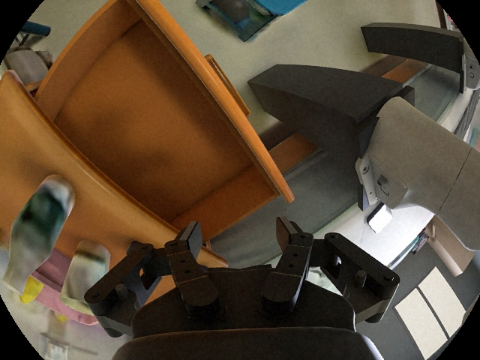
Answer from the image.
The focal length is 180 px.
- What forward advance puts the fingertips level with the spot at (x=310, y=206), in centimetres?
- About 25.2 centimetres.
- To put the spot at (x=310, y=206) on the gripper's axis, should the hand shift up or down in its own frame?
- Down.
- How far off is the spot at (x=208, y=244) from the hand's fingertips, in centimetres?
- About 27.2 centimetres.
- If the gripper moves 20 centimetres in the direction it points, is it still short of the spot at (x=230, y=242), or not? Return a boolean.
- True
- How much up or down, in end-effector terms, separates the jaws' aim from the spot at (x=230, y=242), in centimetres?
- Down by 16.8 centimetres.
